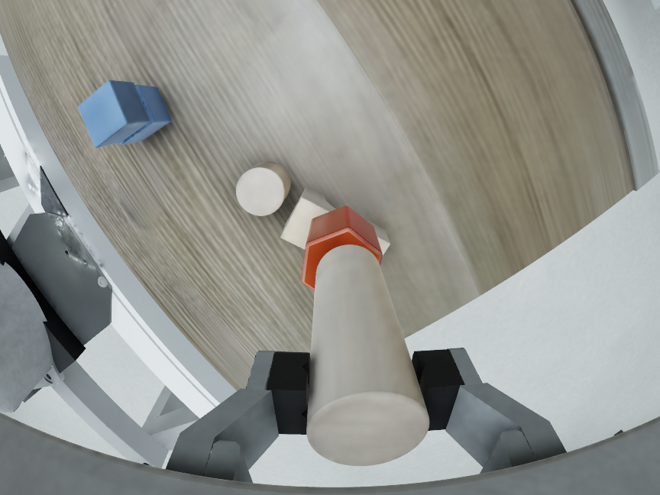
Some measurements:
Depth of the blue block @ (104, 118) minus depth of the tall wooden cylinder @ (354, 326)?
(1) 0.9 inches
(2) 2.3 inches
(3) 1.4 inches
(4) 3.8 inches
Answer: (2)
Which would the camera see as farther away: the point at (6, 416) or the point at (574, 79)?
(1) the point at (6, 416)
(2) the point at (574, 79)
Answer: (2)
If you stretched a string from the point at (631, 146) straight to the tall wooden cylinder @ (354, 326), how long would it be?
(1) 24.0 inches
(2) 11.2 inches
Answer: (2)
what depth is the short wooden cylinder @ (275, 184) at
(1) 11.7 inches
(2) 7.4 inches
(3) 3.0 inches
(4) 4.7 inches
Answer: (2)
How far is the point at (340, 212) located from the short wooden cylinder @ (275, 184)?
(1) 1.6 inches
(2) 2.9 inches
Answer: (1)
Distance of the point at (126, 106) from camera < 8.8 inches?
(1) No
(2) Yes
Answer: (2)
